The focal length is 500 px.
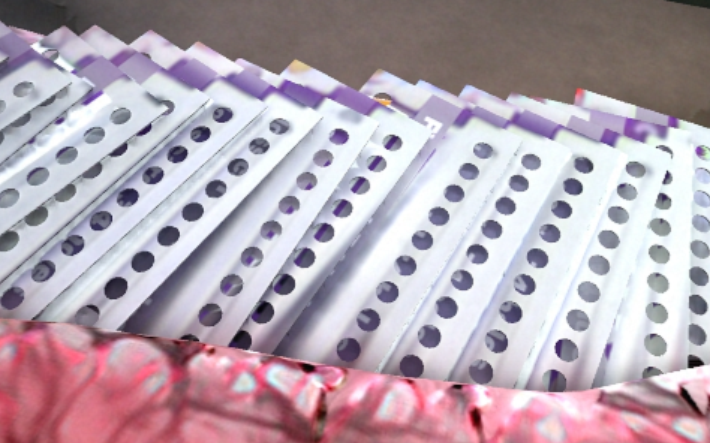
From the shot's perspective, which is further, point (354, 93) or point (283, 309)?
point (354, 93)

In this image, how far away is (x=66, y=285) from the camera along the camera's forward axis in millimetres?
190

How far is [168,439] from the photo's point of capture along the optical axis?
0.16m

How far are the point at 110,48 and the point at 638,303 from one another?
0.27 m

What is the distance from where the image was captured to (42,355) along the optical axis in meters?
0.17

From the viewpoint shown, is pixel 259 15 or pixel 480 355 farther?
pixel 259 15

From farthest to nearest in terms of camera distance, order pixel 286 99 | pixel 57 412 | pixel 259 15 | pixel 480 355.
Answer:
1. pixel 259 15
2. pixel 286 99
3. pixel 480 355
4. pixel 57 412

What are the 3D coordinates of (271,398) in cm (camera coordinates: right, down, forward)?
(-2.9, 6.1, 17.4)

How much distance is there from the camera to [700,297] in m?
0.23

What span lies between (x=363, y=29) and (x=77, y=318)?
141.0 cm

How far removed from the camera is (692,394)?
185 mm

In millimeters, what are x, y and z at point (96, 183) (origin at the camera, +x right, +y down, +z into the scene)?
(-107, -16, 208)

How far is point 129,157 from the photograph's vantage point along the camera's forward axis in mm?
213

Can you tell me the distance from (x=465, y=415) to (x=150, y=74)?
0.659 feet

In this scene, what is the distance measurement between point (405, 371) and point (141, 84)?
6.85 inches

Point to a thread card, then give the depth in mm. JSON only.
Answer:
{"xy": [629, 344], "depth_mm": 208}

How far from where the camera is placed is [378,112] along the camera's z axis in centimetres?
24.1

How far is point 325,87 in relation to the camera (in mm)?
248
